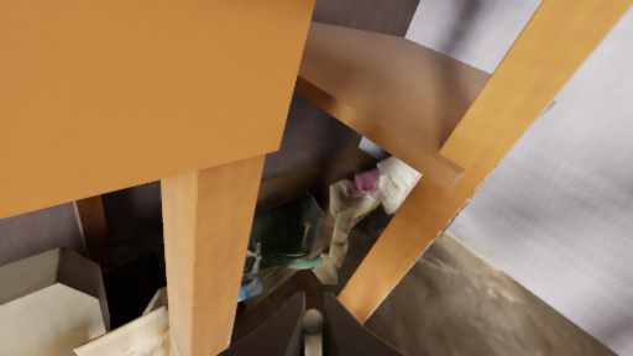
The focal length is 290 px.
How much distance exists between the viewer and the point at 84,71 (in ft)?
0.24

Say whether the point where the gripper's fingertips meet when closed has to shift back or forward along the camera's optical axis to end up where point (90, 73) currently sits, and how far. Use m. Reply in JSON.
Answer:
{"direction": "back", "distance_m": 0.017}

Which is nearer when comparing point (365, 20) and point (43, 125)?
point (43, 125)

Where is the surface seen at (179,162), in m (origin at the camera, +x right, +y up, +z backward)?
(-0.052, 0.006, -0.111)

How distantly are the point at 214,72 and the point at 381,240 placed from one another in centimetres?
32.6

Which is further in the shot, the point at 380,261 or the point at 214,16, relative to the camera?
the point at 380,261

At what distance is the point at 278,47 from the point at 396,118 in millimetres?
277

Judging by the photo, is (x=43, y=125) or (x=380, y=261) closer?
(x=43, y=125)

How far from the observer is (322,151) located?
51.85 inches

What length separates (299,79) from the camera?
39.1 cm

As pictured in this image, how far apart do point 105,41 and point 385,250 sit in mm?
360

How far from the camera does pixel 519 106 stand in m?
0.26

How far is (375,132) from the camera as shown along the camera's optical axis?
1.094ft

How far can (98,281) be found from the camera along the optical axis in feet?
1.43

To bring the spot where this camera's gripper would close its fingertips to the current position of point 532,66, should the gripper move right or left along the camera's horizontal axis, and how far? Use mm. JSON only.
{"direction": "right", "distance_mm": 183}

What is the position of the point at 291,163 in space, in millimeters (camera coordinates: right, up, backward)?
(-104, 59, -1199)

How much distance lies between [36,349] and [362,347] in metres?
0.50

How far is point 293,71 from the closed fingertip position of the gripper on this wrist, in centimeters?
9.4

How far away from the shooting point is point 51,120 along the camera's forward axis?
7.5 cm

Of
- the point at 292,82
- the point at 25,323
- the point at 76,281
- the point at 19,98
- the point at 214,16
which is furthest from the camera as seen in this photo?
the point at 76,281

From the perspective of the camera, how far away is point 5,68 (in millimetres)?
64

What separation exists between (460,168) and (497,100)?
0.07 meters

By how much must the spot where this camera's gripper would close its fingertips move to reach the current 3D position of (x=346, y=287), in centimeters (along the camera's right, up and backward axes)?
(4.6, -12.2, -34.4)

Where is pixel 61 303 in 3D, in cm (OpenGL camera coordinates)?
(-32.1, -15.8, -36.6)

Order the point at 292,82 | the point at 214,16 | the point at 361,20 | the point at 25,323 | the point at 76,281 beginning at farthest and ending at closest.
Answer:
the point at 361,20
the point at 76,281
the point at 25,323
the point at 292,82
the point at 214,16

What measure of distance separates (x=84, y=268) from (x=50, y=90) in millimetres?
487

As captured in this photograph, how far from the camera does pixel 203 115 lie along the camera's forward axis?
10.6 centimetres
